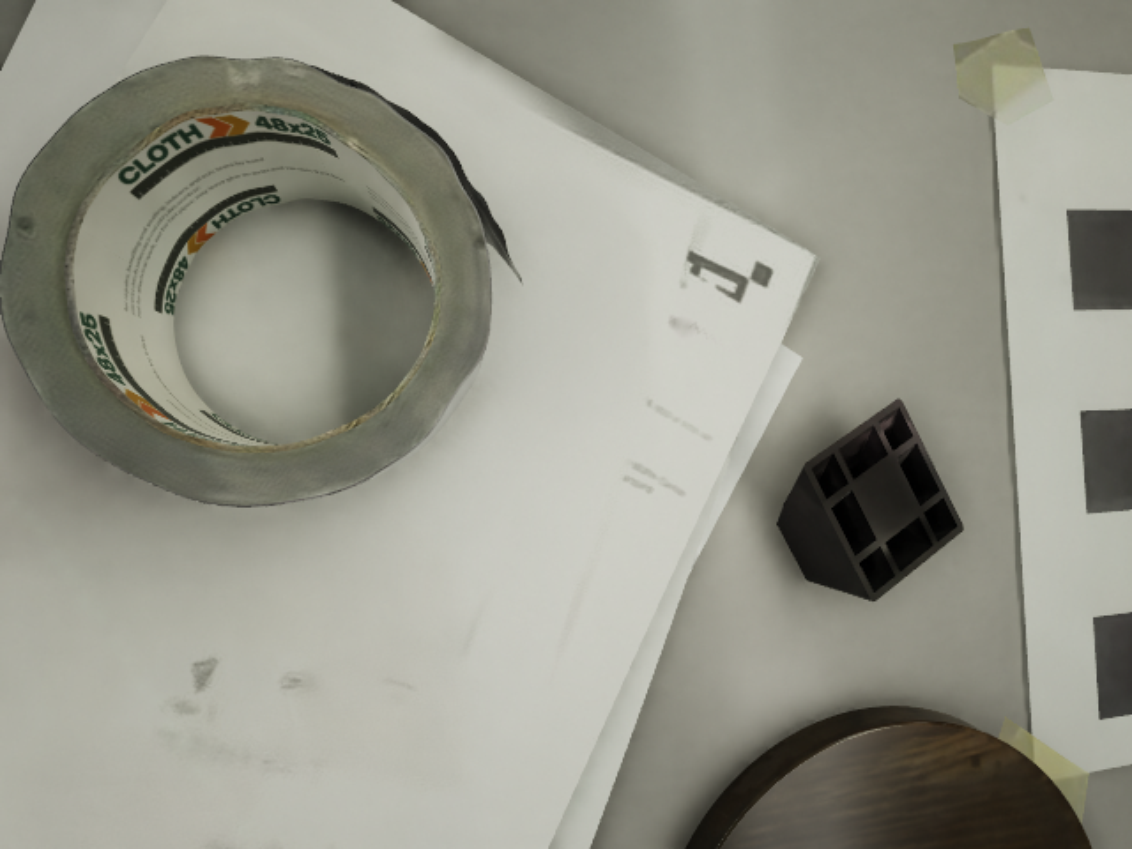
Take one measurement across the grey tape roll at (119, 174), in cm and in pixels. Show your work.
Actual size ≈ 10.1 cm
Edge pixels: (146, 480), (348, 77)
Size in pixels = √((348 - 146)² + (480 - 77)²) = 451 px
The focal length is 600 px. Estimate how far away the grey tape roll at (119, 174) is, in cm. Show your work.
Depth = focal length · actual size / size in pixels = 600 · 10.1 / 451 = 13.4 cm
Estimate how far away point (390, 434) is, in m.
0.140
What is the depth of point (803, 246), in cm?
22.1
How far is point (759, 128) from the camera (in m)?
0.219
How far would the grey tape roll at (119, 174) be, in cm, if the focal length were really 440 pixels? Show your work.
Depth = focal length · actual size / size in pixels = 440 · 10.1 / 451 = 9.9 cm
